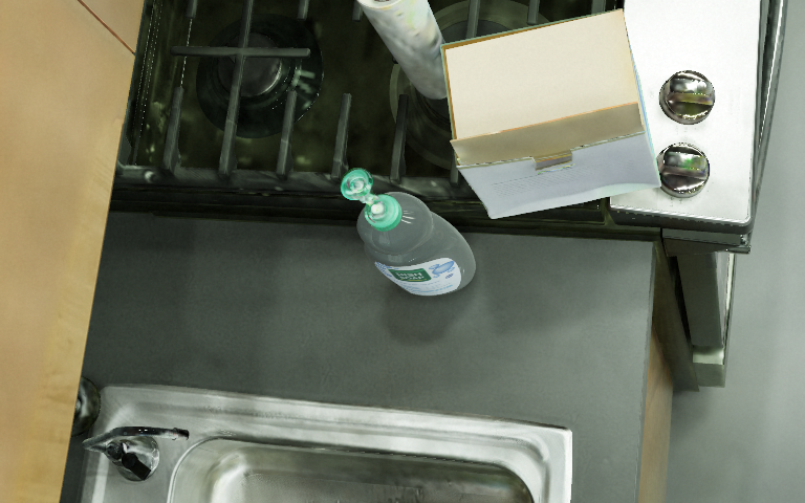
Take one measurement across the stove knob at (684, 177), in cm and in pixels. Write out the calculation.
Real size ≈ 5.1 cm
Opposite edges: (679, 142), (688, 198)
Size in the image = √((688 - 679)² + (198 - 142)²) = 57 px
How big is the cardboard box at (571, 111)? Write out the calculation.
Real size ≈ 15.8 cm
Opposite edges: (451, 135), (643, 97)
Size in the image = √((643 - 451)² + (135 - 97)²) = 196 px
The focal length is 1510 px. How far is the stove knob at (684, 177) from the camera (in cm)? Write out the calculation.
Depth = focal length × real size / size in the image = 1510 × 5.1 / 57 = 135.1 cm
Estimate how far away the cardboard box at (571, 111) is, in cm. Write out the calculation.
Depth = focal length × real size / size in the image = 1510 × 15.8 / 196 = 121.7 cm
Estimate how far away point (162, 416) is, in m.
1.52
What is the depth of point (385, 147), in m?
1.51
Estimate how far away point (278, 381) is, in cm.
150.8
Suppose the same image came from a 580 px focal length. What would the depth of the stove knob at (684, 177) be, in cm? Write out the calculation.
Depth = focal length × real size / size in the image = 580 × 5.1 / 57 = 51.9 cm
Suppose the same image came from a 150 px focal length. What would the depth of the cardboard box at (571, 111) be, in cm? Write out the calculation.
Depth = focal length × real size / size in the image = 150 × 15.8 / 196 = 12.1 cm
